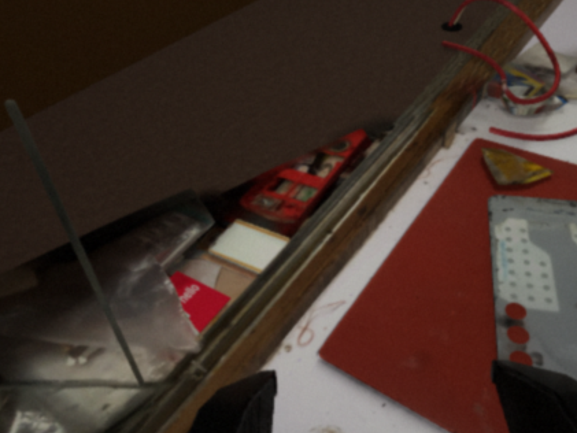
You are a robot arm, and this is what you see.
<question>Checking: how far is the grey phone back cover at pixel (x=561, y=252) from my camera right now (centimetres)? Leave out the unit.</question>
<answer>30.3</answer>
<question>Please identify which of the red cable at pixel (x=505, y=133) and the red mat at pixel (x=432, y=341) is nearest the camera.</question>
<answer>red mat</answer>
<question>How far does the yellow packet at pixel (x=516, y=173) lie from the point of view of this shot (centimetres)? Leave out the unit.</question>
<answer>36.1</answer>
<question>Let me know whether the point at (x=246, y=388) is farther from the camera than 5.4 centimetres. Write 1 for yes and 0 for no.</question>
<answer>1</answer>
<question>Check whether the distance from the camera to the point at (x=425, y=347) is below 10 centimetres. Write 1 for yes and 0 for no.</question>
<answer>0</answer>
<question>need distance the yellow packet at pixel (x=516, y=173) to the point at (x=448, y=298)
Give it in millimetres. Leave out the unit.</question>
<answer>138</answer>
